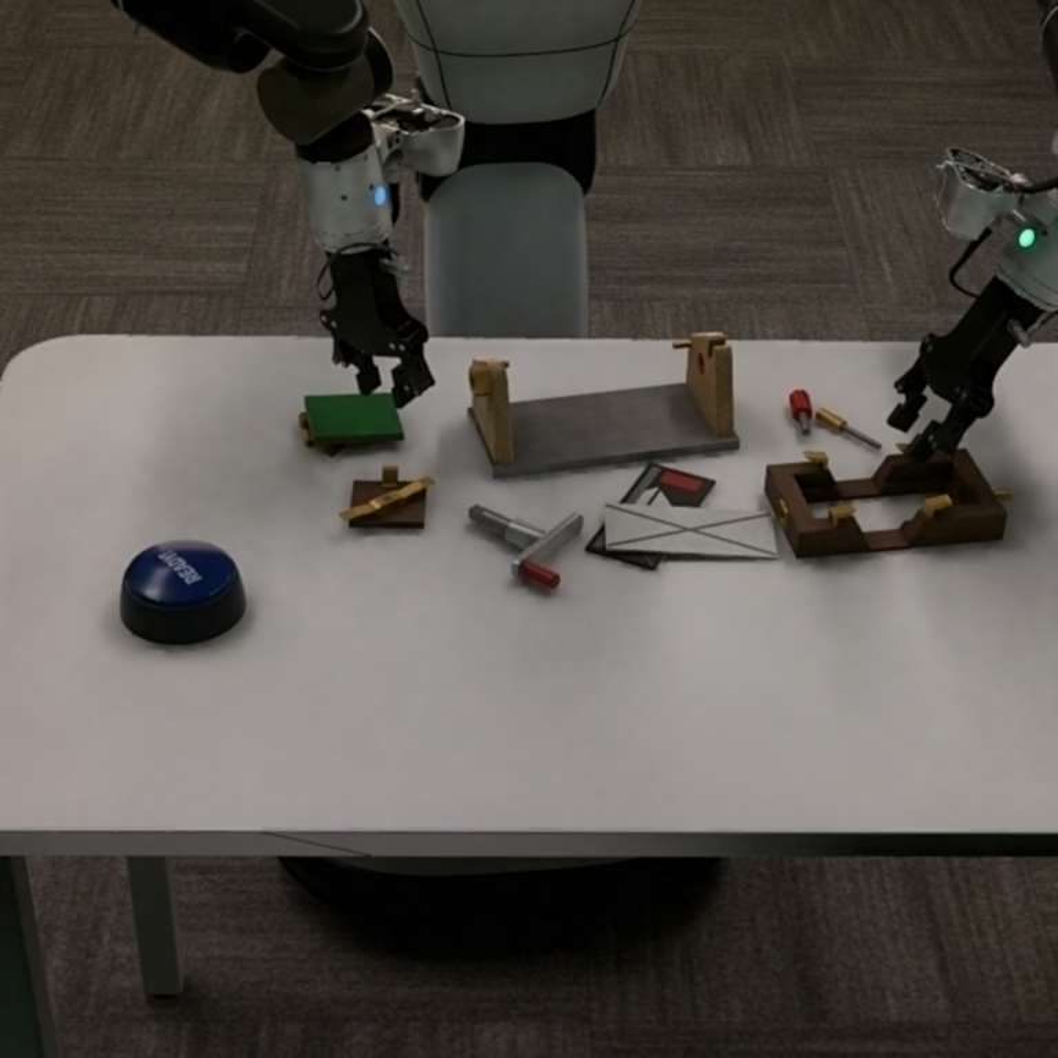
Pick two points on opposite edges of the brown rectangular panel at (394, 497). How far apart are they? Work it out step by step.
Real size: about 5.7 cm
Opposite edges: (351, 495), (426, 499)
Size in pixels = sqrt((426 - 351)^2 + (499 - 495)^2) = 75 px
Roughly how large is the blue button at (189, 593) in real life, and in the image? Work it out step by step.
Real size: about 8.5 cm
Opposite edges: (120, 593), (244, 593)
Size in pixels = 244 - 120 = 124 px
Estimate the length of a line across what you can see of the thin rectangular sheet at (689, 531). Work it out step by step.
Real size: about 12.6 cm
Opposite edges: (604, 526), (774, 536)
Size in pixels = sqrt((774 - 604)^2 + (536 - 526)^2) = 170 px
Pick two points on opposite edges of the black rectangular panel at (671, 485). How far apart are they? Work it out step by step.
Real size: about 6.0 cm
Opposite edges: (633, 483), (711, 488)
Size in pixels = sqrt((711 - 633)^2 + (488 - 483)^2) = 78 px
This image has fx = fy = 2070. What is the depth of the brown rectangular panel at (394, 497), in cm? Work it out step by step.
Distance from the camera = focal length * real size / size in pixels = 2070 * 5.7 / 75 = 157.3 cm
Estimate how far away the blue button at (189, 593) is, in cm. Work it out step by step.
Distance from the camera = focal length * real size / size in pixels = 2070 * 8.5 / 124 = 141.9 cm
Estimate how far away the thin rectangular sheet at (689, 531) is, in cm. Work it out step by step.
Distance from the camera = focal length * real size / size in pixels = 2070 * 12.6 / 170 = 153.4 cm
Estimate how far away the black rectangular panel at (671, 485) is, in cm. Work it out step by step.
Distance from the camera = focal length * real size / size in pixels = 2070 * 6.0 / 78 = 159.2 cm
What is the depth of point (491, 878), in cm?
214.2
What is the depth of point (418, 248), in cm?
347.7
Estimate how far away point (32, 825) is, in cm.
127.7
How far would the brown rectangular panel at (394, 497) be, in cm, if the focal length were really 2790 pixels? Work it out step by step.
Distance from the camera = focal length * real size / size in pixels = 2790 * 5.7 / 75 = 212.0 cm
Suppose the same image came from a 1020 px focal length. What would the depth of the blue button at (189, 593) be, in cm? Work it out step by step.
Distance from the camera = focal length * real size / size in pixels = 1020 * 8.5 / 124 = 69.9 cm
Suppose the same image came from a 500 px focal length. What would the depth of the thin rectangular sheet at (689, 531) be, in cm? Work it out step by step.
Distance from the camera = focal length * real size / size in pixels = 500 * 12.6 / 170 = 37.1 cm
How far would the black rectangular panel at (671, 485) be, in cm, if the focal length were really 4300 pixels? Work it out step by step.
Distance from the camera = focal length * real size / size in pixels = 4300 * 6.0 / 78 = 330.8 cm
